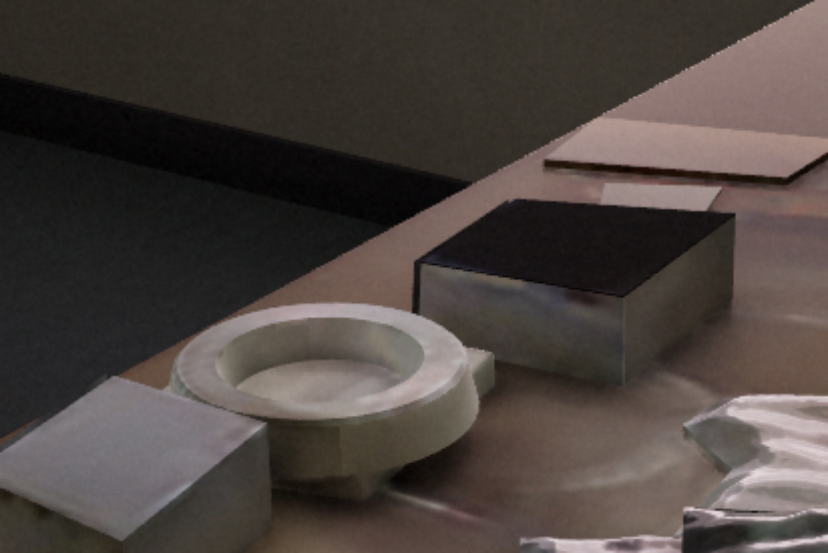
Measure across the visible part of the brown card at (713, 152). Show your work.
True size ≈ 12.5 cm
Opposite edges: (567, 141), (823, 161)
Size in the image = √((823 - 567)² + (161 - 141)²) = 257 px
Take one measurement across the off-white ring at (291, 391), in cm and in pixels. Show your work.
True size ≈ 11.3 cm
Opposite edges: (171, 373), (476, 419)
Size in the image = √((476 - 171)² + (419 - 373)²) = 308 px
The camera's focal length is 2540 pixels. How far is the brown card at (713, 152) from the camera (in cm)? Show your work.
Depth = focal length × true size / size in the image = 2540 × 12.5 / 257 = 123.5 cm
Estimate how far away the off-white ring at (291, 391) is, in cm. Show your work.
Depth = focal length × true size / size in the image = 2540 × 11.3 / 308 = 93.2 cm
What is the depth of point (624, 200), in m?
1.17
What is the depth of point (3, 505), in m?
0.83
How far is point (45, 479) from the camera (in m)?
0.83
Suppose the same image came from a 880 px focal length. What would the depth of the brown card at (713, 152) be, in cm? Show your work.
Depth = focal length × true size / size in the image = 880 × 12.5 / 257 = 42.8 cm
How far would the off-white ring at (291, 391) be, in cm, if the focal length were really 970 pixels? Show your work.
Depth = focal length × true size / size in the image = 970 × 11.3 / 308 = 35.6 cm
